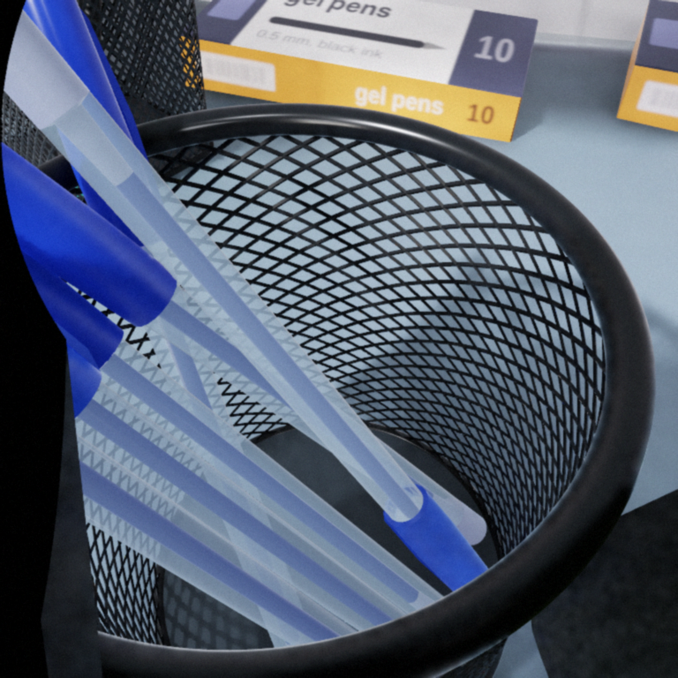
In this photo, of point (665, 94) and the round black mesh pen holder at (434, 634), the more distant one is point (665, 94).
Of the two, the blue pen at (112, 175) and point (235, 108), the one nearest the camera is the blue pen at (112, 175).
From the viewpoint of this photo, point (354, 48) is 288 mm away.
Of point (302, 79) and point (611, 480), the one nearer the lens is point (611, 480).
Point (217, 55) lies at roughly 297 mm from the camera.
